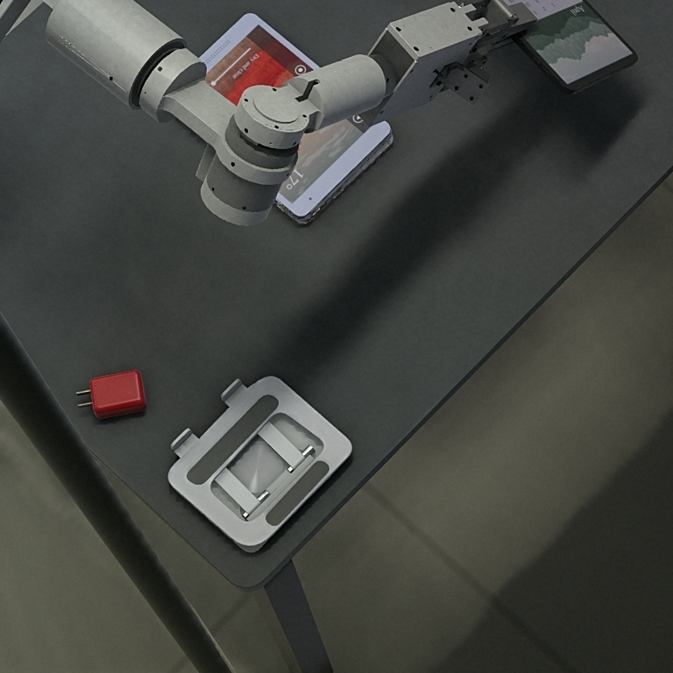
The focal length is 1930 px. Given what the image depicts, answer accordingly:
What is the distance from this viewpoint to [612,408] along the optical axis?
2583 millimetres

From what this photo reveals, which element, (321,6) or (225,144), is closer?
(225,144)

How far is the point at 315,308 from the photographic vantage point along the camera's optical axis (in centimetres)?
186.1

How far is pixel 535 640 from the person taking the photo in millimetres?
2482

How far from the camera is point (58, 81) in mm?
1967

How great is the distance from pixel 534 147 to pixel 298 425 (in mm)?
367

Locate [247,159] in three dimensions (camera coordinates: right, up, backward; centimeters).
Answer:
(-7.1, 14.1, -153.1)

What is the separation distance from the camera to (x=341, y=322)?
1854mm

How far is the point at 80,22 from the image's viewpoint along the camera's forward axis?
5.144 ft

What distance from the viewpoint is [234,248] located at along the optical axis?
188.9 cm

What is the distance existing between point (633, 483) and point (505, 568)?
0.673 feet

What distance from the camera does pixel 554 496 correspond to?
2.55m

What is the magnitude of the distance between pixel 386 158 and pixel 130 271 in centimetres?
27.7

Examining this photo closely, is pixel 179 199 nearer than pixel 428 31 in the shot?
No

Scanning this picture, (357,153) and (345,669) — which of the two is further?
(345,669)

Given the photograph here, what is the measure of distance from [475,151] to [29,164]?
44.7 cm

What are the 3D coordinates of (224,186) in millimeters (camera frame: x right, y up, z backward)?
(-90, 121, -1554)
